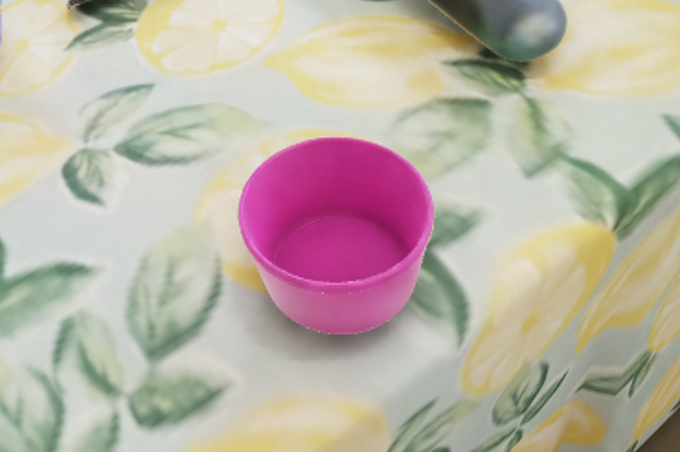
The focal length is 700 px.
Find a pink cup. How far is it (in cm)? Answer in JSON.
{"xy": [344, 217], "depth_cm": 24.4}
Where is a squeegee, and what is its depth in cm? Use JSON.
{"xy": [502, 22], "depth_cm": 27.9}
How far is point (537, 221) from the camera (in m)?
0.239
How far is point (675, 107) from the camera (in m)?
0.269
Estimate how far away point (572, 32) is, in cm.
30.8
